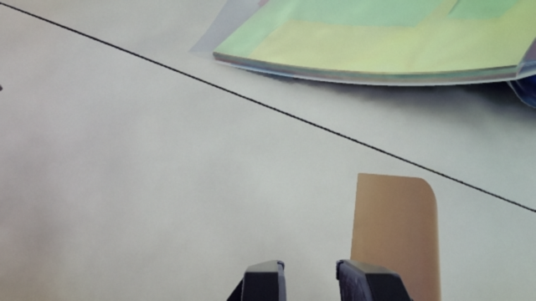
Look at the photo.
What's the planar correction from the current tool axis to pixel (33,288)?
Answer:
Left by 18.6 cm / down by 14.1 cm.
How far apart sideways are the gripper tips and pixel (461,233), and in what direction?
Answer:
Right by 12.1 cm.
need to line the fingers up with pixel (497,171), which way, left or right?
Answer:
Right.
How far ahead of your fingertips is pixel (497,171), counting only the way the gripper faces?
Answer:
24.5 cm.
